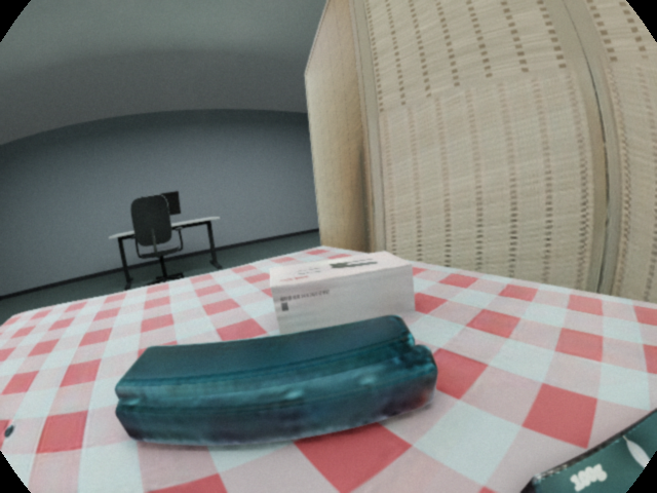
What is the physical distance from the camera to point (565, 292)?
0.207 meters

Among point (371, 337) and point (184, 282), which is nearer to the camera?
point (371, 337)

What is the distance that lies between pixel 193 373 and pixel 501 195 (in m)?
0.481

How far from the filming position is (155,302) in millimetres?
314

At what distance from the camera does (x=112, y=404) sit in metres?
0.115

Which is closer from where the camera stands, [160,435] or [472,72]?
[160,435]

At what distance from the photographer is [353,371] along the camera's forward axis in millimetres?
123

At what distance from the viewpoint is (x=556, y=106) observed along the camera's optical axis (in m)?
0.264

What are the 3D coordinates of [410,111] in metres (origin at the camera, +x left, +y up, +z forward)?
(-0.176, 0.291, 0.505)

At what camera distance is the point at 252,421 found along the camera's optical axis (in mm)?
98

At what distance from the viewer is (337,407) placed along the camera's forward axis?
10.5 cm

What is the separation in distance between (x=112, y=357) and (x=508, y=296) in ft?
1.287

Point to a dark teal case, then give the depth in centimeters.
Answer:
(392,370), 11.9 centimeters

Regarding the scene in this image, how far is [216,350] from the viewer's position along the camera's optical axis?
13.4cm

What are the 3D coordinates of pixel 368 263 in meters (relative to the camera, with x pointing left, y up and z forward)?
(-0.037, -0.016, 0.244)

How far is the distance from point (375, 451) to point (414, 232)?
51.1cm

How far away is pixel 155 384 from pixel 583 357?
26.1cm

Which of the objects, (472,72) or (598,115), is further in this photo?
(472,72)
